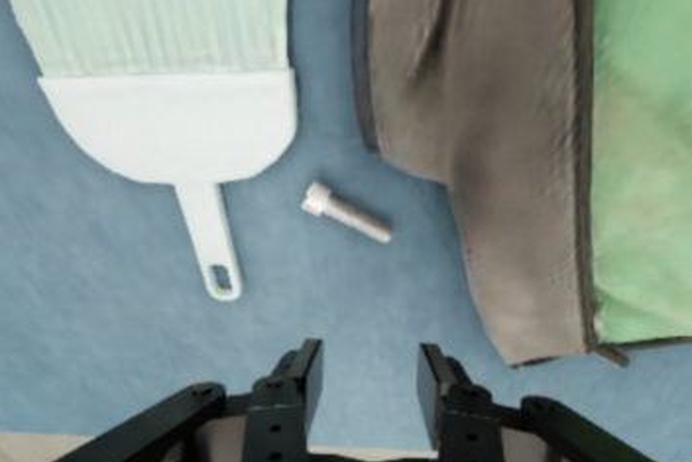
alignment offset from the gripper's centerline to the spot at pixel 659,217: Right by 13.9 centimeters, up by 5.8 centimeters.
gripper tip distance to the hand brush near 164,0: 17.0 centimeters.
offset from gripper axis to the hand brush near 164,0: Left by 8.4 centimeters, up by 14.6 centimeters.
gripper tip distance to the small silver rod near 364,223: 8.1 centimeters.
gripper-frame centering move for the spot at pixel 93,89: Left by 12.7 centimeters, up by 11.6 centimeters.
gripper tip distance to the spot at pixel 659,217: 15.7 centimeters.
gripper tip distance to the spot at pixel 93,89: 17.6 centimeters.
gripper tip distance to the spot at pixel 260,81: 13.1 centimeters.
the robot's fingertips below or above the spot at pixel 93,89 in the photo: Below.
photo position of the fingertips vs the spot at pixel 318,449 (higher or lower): Higher.
